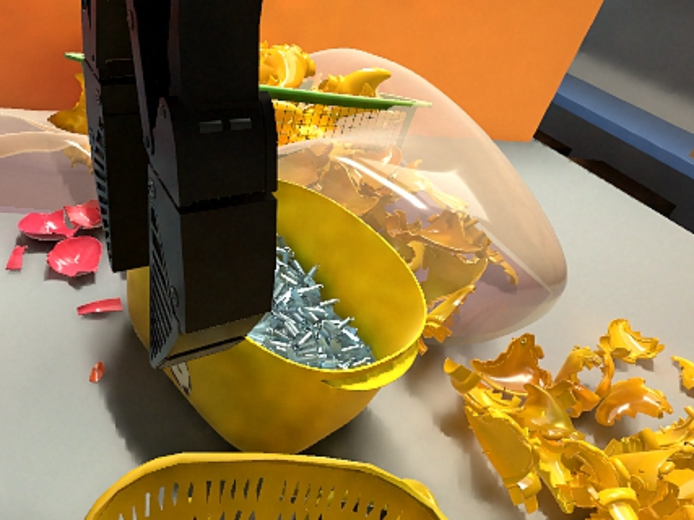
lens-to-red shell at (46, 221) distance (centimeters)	47
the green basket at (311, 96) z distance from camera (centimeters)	51
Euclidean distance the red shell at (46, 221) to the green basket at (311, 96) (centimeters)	26
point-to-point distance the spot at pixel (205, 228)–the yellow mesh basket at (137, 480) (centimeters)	16
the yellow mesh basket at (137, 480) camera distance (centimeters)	24
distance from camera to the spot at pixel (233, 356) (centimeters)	29
